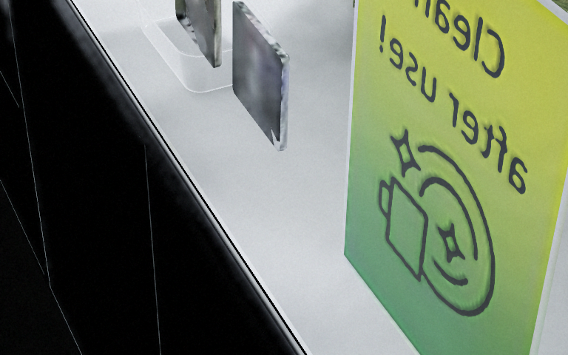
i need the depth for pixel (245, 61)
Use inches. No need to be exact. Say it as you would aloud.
thirty-six inches

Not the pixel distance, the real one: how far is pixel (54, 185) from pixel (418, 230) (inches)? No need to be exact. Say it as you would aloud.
forty-seven inches

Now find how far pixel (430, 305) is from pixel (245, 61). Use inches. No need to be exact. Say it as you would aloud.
eleven inches

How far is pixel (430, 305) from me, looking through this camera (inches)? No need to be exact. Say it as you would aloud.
twenty-nine inches

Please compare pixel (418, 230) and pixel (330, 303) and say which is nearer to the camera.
pixel (418, 230)

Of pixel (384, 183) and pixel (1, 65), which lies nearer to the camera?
pixel (384, 183)

